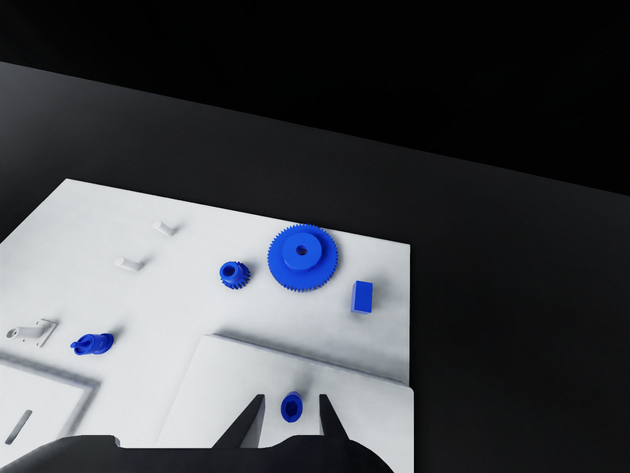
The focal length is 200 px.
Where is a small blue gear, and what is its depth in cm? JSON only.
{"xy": [230, 279], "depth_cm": 15.3}
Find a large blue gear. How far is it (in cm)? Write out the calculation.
Location: (295, 278)
Edges: (267, 258), (338, 258)
Apparent size = 338 - 267 = 71 px
Actual size ≈ 6.2 cm
Distance = focal length · actual size / apparent size = 200 · 6.2 / 71 = 17.5 cm
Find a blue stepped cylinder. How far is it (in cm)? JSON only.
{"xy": [98, 346], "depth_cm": 14.2}
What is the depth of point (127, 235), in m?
0.193
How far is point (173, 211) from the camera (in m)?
0.205
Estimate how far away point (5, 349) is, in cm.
15.0
